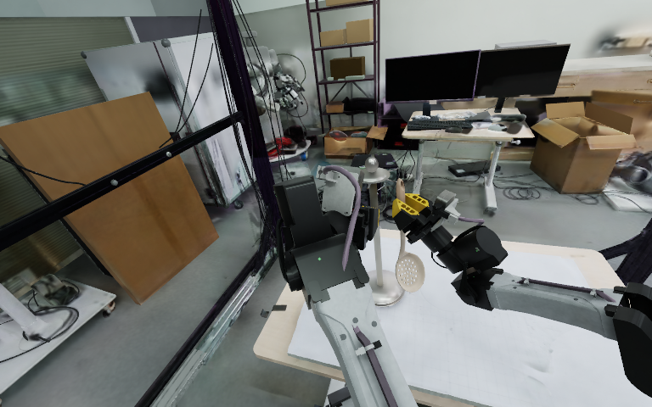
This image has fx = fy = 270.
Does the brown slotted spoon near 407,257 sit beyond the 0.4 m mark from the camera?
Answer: yes
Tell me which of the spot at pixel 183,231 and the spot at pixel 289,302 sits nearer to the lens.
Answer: the spot at pixel 289,302
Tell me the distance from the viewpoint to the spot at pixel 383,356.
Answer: approx. 0.244 m
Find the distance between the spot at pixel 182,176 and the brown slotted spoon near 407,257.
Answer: approx. 1.765 m
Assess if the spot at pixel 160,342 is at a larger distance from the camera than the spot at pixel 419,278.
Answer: yes
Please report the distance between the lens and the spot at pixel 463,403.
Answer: approx. 0.597 m
